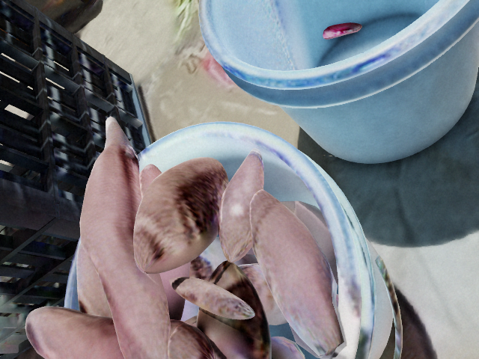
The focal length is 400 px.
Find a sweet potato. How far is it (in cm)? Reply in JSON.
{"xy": [167, 223], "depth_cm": 19.2}
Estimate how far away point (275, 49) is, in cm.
40.5
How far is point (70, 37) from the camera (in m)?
0.554
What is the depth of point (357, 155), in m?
0.386
